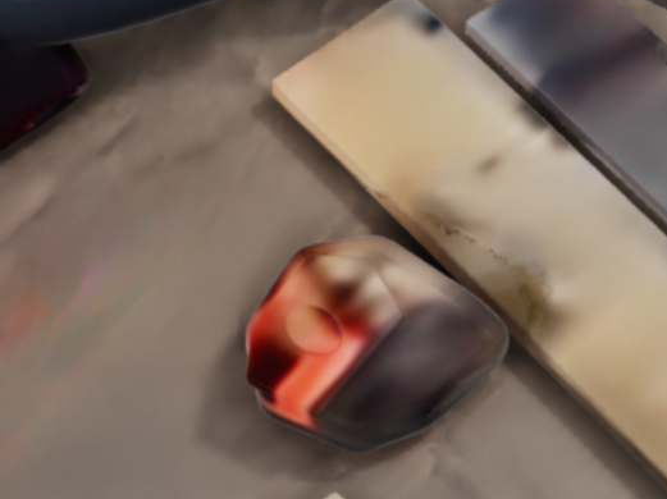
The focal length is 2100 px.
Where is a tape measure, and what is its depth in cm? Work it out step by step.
Location: (379, 371)
Edge pixels: (270, 289), (451, 408)
Size in pixels = √((451 − 270)² + (408 − 289)²) = 217 px
Physical size ≈ 8.4 cm
Depth = focal length × physical size / size in pixels = 2100 × 8.4 / 217 = 81.3 cm
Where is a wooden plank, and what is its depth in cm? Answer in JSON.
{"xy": [435, 110], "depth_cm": 87.6}
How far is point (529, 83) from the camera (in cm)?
88.5
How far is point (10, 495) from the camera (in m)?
0.78
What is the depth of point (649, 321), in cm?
83.0
